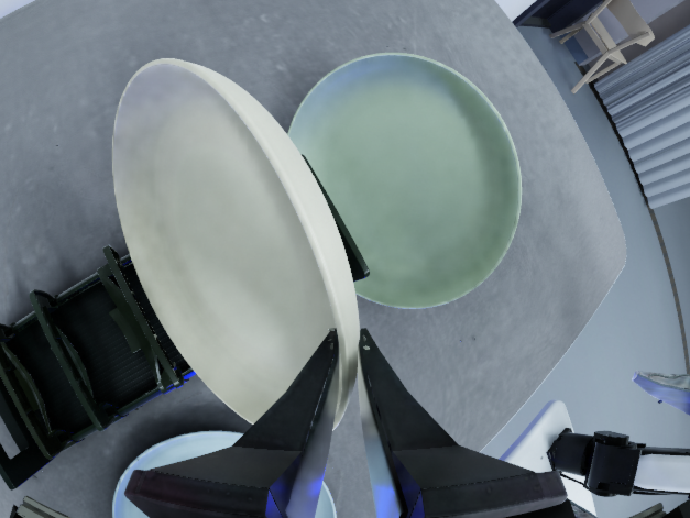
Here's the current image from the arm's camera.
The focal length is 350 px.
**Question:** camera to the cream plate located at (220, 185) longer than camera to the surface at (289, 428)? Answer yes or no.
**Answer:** yes

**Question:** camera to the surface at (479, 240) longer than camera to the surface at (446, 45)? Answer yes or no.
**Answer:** no

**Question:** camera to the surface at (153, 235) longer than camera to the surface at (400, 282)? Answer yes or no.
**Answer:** no

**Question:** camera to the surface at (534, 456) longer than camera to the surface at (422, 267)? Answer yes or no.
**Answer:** yes

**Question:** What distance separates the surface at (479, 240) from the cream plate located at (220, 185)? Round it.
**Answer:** ~18cm

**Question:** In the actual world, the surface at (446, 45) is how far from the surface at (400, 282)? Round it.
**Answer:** ~39cm

